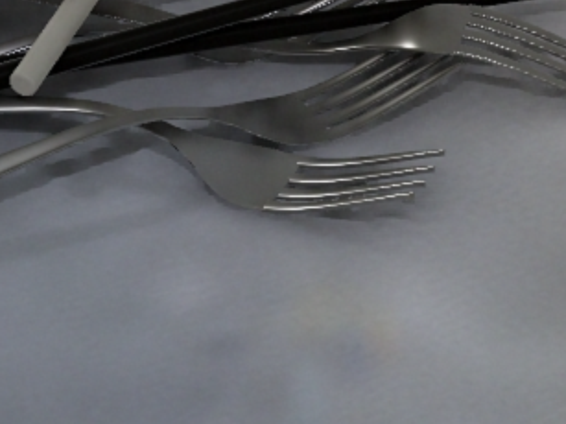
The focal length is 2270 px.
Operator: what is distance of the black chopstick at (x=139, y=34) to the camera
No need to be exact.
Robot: 58 cm
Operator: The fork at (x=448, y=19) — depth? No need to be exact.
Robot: 58 cm
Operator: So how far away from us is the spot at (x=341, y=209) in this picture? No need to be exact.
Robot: 54 cm
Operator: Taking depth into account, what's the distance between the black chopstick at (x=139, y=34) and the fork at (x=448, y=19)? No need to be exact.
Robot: 8 cm
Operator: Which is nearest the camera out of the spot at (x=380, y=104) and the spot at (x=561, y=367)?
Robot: the spot at (x=561, y=367)
